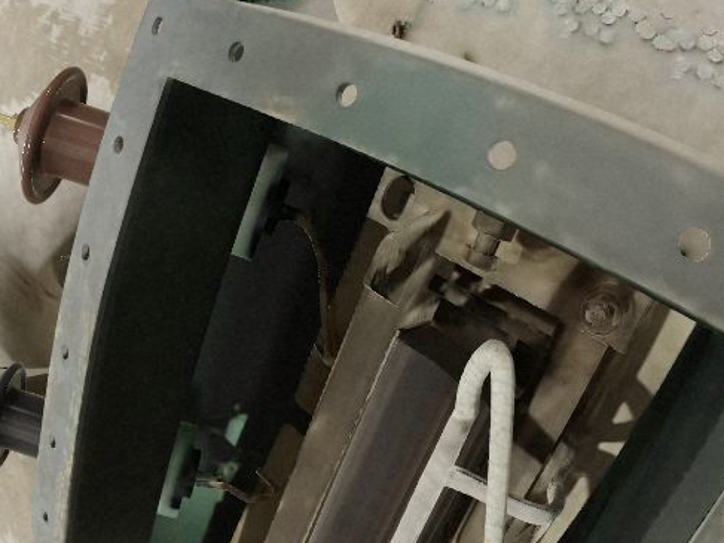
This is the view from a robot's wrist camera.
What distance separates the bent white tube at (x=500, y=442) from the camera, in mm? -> 288 mm.
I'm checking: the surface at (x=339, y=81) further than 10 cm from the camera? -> Yes.
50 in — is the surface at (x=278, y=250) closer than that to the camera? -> Yes.
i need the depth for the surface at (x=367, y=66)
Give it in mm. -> Estimated at 223 mm.
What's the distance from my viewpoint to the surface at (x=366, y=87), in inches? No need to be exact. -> 9 in, roughly.
